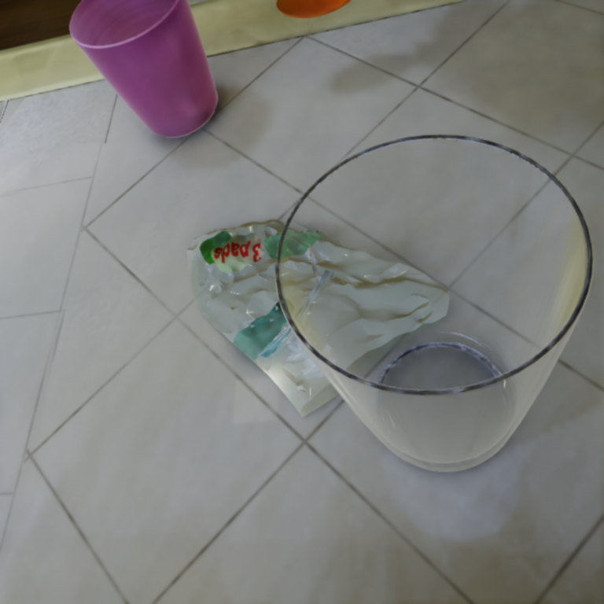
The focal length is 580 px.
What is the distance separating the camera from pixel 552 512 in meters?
0.238

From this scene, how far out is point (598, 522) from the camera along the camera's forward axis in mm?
232

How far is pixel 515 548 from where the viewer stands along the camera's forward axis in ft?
0.771

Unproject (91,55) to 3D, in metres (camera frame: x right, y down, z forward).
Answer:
(-0.127, -0.148, 0.347)

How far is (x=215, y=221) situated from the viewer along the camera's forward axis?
1.191 feet

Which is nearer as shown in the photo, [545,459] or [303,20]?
[545,459]

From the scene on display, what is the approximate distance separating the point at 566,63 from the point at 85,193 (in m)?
0.327

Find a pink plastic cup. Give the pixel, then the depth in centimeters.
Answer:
(164, 82), 36.2 centimeters

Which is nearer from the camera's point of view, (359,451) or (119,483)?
(359,451)

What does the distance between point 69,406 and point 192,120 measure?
20.6 cm

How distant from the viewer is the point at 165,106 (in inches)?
14.91

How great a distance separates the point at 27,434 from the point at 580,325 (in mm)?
295

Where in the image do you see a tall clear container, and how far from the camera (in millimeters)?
[448,262], 232 millimeters

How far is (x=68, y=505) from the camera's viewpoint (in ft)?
0.964

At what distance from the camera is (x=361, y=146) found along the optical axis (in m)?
0.363

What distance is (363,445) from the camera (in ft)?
0.889

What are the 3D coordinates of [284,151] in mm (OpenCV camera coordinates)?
(-12, -99, 378)

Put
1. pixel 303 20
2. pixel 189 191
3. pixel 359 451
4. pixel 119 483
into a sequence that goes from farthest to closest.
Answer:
pixel 303 20
pixel 189 191
pixel 119 483
pixel 359 451

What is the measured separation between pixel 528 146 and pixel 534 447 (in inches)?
6.86
